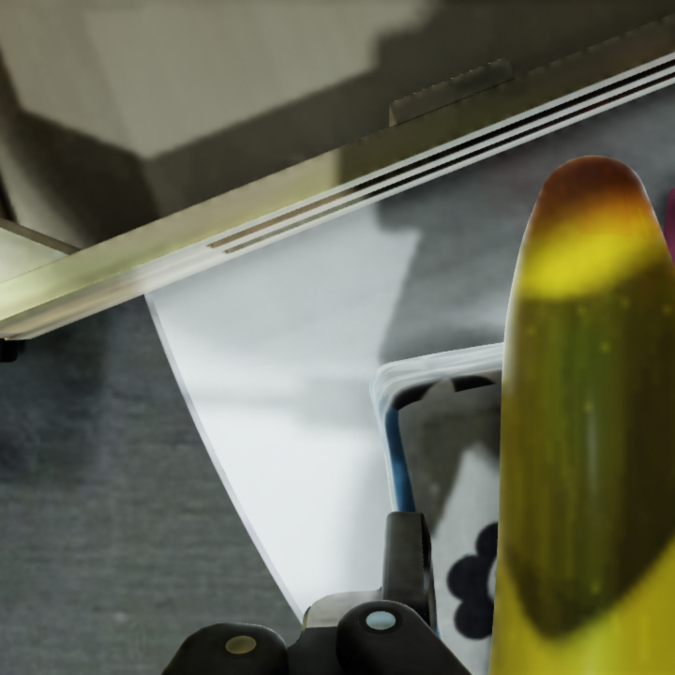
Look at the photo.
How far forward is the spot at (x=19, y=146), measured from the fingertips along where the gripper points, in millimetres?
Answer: about 105 mm
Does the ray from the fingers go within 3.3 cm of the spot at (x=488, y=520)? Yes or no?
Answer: yes
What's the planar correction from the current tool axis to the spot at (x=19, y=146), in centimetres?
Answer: 15.0 cm left, then 7.8 cm up
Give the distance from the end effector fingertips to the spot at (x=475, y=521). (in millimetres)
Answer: about 22 mm
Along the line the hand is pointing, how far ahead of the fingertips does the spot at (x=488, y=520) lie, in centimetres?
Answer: about 1.2 cm
